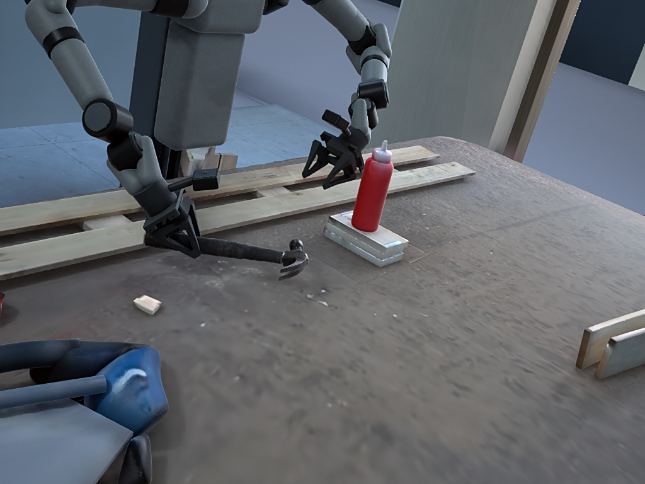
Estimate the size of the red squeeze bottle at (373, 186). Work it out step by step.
Real size ≈ 14.6 cm
Edge pixels: (362, 231), (380, 162)
Apparent size = √((380 - 362)² + (231 - 162)²) = 71 px
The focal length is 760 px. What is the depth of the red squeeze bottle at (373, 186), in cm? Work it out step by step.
Depth = focal length × real size / apparent size = 760 × 14.6 / 71 = 156.3 cm
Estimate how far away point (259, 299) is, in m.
1.280
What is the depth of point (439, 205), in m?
1.903
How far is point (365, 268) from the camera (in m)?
1.481
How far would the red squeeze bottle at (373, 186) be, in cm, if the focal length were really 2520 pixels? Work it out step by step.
Depth = focal length × real size / apparent size = 2520 × 14.6 / 71 = 518.2 cm
